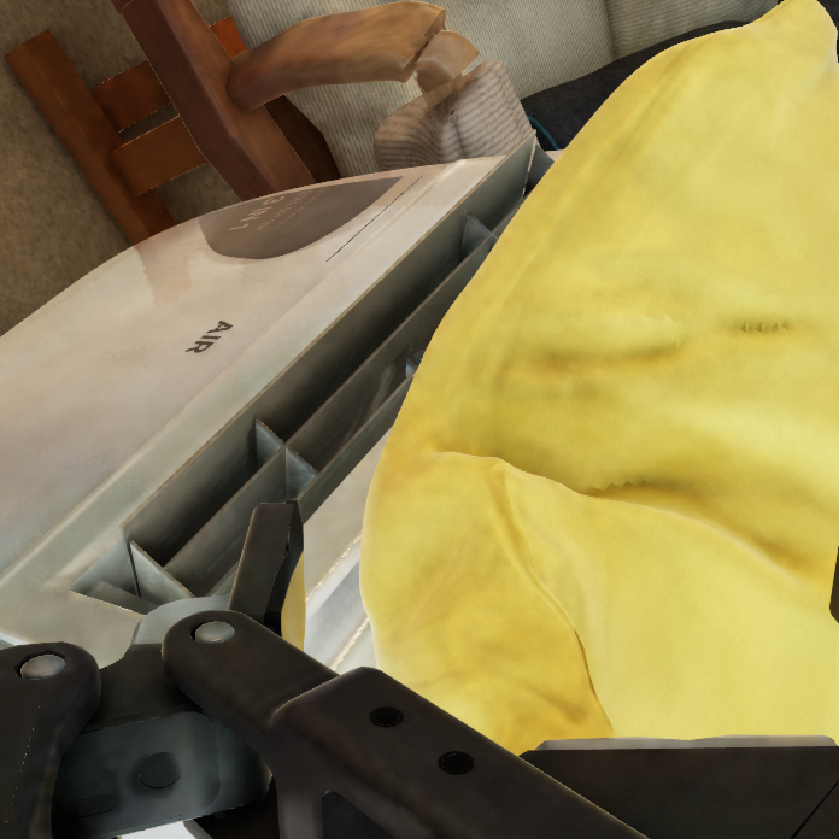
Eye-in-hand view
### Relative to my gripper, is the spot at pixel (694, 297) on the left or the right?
right

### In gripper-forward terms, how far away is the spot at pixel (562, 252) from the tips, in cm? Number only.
14.9

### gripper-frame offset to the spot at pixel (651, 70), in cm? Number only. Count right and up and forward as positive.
6.1, 6.9, 19.8

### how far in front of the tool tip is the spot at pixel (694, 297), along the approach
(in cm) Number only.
13.9

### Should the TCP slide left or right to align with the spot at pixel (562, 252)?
right

